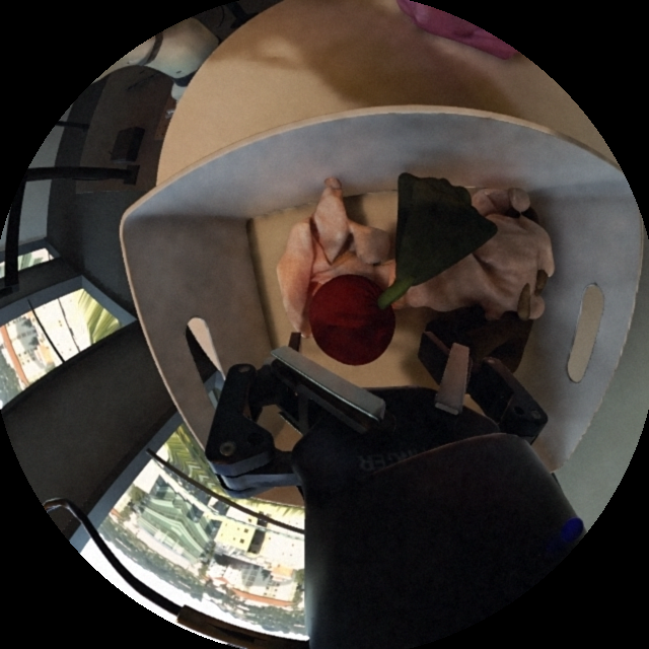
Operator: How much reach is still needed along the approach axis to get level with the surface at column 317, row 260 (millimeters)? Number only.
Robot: 47
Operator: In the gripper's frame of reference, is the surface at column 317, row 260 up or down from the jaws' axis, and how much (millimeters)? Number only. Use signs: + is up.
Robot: 51
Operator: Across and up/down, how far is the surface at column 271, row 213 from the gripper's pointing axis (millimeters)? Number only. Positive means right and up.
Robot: [-83, 100]
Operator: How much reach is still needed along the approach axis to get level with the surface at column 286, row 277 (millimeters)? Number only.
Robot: 42
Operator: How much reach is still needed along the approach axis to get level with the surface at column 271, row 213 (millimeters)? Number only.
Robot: 113
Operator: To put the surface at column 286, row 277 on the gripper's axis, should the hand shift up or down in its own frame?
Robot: up
